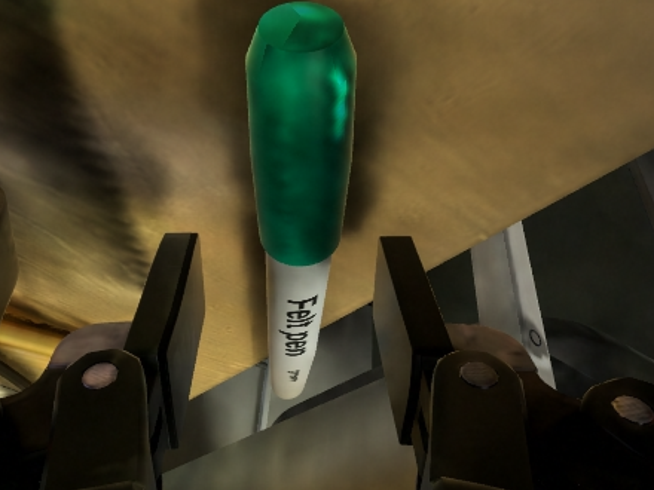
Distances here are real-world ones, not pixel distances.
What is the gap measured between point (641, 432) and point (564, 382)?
0.173 meters

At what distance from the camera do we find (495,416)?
74mm

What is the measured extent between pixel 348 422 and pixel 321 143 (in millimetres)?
210

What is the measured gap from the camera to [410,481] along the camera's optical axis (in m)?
0.227

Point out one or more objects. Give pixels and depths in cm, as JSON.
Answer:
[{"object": "marker", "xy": [296, 284], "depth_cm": 12.6}]

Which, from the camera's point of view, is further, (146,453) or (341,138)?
(341,138)

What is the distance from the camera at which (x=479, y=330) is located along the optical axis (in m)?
0.097

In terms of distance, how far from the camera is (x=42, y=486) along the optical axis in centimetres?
6.2

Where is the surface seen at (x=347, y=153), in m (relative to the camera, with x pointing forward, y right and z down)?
(0.097, 0.003, -0.016)

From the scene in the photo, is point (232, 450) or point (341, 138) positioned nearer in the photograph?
point (341, 138)

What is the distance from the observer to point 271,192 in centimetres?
10.0

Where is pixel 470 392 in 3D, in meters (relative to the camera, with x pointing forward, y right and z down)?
(0.077, 0.019, 0.019)

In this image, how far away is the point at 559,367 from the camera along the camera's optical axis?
0.237 metres

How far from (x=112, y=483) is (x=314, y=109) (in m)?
0.055

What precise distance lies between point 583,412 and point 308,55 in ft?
0.197

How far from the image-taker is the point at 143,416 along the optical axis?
71 millimetres

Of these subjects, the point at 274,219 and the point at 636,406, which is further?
the point at 274,219

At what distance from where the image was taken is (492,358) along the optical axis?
0.083 meters
